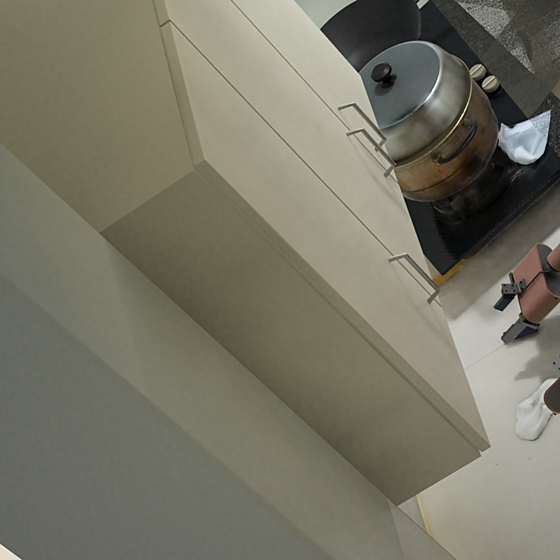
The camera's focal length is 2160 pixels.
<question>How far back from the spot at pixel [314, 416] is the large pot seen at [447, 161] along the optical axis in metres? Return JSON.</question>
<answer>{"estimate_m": 1.21}</answer>
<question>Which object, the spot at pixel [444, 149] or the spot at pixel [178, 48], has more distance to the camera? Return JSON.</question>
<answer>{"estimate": "spot at pixel [444, 149]"}</answer>
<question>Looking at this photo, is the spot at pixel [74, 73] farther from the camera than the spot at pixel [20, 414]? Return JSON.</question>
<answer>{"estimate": true}</answer>
